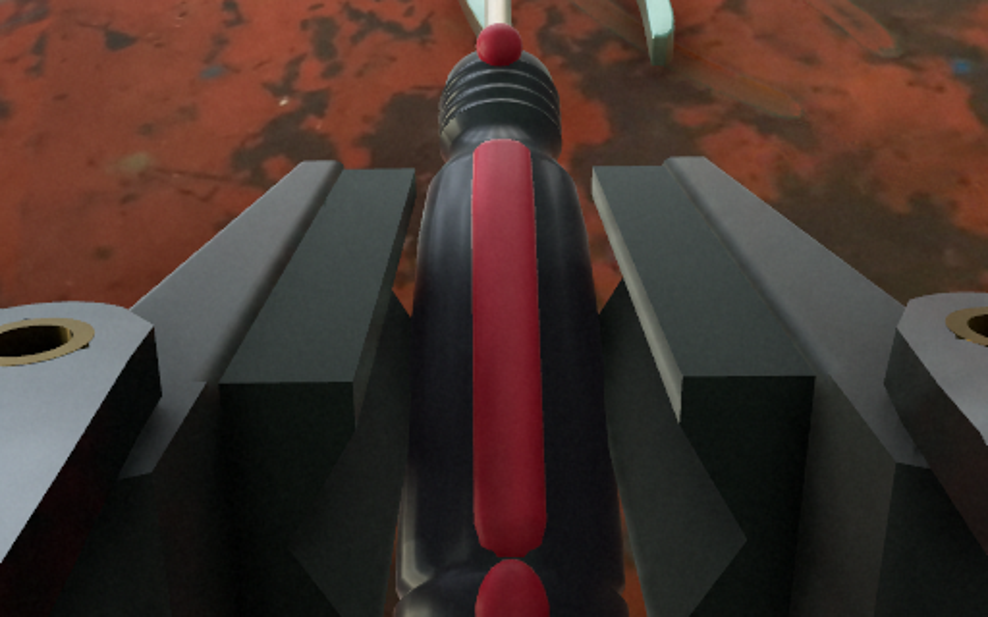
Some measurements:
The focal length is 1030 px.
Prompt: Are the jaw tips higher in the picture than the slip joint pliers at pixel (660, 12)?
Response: no

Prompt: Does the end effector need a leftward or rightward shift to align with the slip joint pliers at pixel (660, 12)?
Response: right

